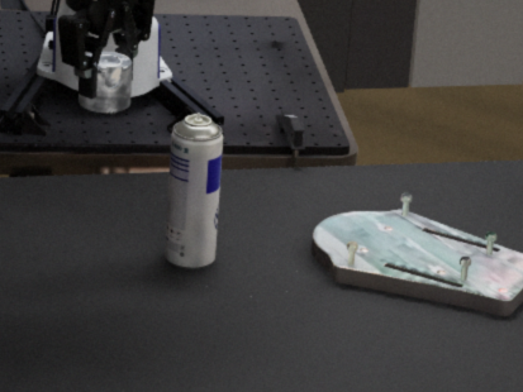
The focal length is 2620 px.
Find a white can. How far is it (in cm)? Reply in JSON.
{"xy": [199, 158], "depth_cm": 303.6}
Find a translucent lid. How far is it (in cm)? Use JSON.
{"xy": [120, 82], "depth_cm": 291.6}
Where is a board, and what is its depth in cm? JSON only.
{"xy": [370, 258], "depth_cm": 311.0}
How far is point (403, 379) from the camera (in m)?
2.893
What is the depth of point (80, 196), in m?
3.256
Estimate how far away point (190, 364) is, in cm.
288.7
